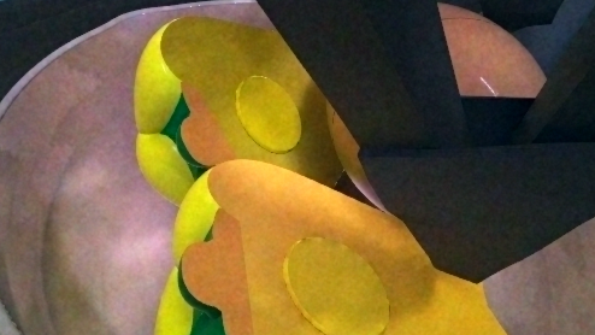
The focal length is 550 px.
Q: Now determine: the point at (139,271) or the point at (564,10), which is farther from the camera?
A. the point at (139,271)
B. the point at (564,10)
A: B
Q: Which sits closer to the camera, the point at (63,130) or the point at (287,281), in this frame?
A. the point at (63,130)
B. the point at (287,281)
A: B
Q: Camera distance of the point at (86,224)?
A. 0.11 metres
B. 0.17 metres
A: A
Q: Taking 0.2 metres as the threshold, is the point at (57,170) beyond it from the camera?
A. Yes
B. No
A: B
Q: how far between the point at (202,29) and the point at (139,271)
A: 0.05 metres
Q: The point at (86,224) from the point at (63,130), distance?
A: 0.02 metres
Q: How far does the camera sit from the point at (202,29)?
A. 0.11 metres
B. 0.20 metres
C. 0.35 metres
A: A
